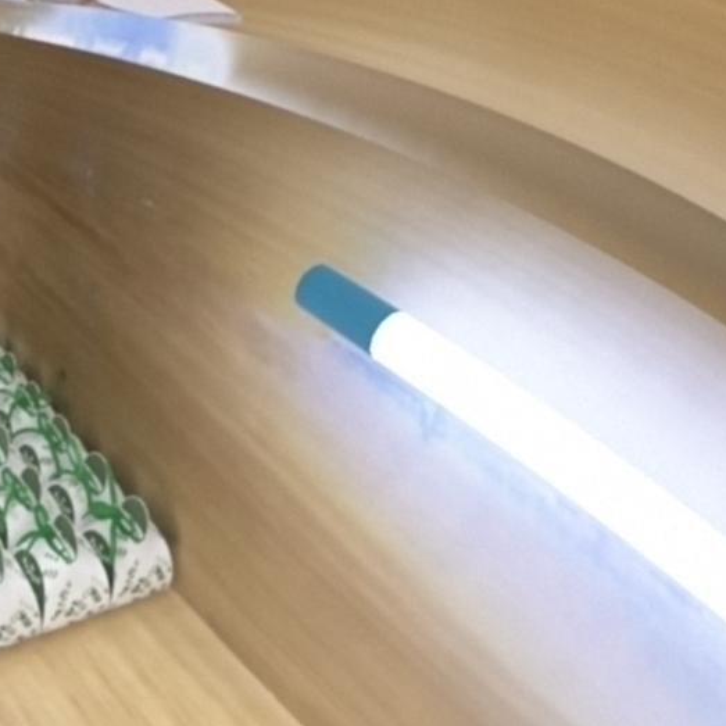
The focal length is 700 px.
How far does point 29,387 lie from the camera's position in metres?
0.716

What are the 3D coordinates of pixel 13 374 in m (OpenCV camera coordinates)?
(-0.400, -0.006, 0.744)

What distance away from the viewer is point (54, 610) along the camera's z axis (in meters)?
0.514

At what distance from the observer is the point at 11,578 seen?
485 millimetres

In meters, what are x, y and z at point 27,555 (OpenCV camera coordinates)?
(-0.274, 0.143, 0.507)

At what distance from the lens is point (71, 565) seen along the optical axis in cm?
52.5

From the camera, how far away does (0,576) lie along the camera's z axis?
1.562 ft

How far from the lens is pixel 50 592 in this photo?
510 millimetres

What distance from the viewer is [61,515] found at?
0.541 metres

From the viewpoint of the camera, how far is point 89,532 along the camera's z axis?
0.589m

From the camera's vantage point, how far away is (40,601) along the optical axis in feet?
1.685
